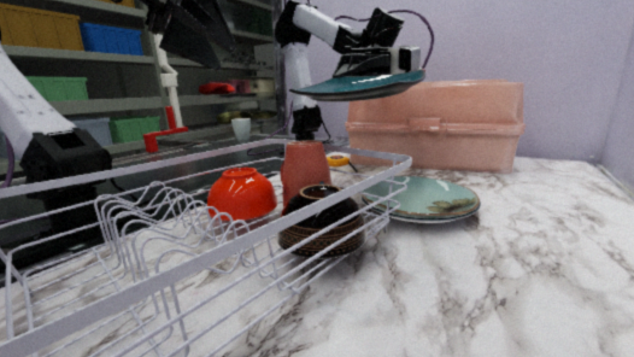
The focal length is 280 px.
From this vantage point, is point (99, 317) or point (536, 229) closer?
point (99, 317)

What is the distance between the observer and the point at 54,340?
0.425 ft

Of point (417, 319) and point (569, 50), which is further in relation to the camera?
point (569, 50)

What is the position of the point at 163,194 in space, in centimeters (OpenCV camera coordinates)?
(-33.0, 3.4, 62.7)

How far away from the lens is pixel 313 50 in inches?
45.31

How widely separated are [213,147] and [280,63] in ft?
1.64

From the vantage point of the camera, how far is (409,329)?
0.25 metres

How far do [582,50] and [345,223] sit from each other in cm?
87.4

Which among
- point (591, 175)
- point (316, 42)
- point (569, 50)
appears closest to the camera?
point (591, 175)

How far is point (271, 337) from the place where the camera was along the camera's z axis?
25.6 centimetres

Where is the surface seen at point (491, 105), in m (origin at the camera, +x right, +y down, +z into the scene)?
(0.400, -0.167, 0.614)

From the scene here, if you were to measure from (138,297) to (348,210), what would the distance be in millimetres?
216

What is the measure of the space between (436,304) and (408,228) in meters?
0.16

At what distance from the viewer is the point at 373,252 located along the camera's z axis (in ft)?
1.22

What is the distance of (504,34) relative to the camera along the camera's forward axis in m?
0.79

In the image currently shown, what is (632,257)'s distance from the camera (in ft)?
1.07

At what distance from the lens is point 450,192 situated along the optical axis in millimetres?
510
